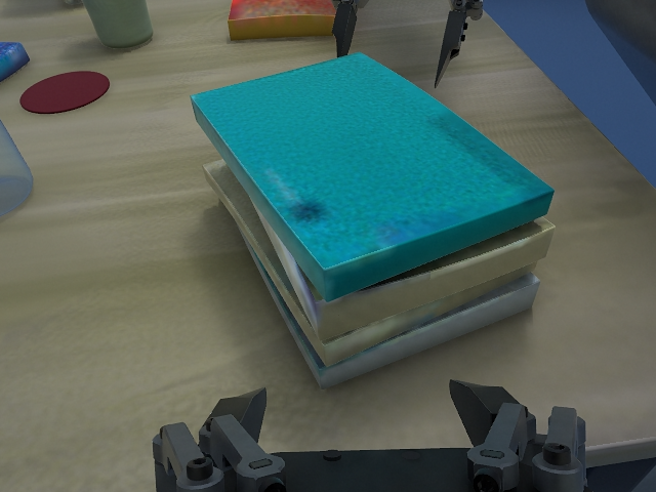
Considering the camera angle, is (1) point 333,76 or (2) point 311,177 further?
(1) point 333,76

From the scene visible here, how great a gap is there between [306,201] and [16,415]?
0.649 feet

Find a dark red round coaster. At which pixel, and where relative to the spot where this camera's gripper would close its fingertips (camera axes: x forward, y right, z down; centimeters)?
(88, 85), offset (33.1, -27.1, -23.5)

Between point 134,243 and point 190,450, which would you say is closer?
point 190,450

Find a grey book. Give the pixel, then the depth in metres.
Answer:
(521, 293), 0.300 metres

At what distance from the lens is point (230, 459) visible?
130mm

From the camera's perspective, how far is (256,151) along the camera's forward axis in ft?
0.955

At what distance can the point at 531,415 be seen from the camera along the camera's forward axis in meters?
0.156

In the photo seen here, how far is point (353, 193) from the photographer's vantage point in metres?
0.260

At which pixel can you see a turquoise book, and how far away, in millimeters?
[337, 198], 257 millimeters

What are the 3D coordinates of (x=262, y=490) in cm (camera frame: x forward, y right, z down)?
(10.8, -1.4, 5.1)

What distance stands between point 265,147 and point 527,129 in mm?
270

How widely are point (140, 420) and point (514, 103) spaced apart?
1.369 feet

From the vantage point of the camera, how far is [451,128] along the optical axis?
30.1 centimetres

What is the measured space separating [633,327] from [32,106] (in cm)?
56.8

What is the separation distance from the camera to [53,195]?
16.71 inches

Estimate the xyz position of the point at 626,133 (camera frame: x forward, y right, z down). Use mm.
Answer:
(1714, 988, -371)

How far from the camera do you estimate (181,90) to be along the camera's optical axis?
0.545 meters

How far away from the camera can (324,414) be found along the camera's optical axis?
0.273 m

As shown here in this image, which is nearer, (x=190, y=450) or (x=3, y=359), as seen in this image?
(x=190, y=450)
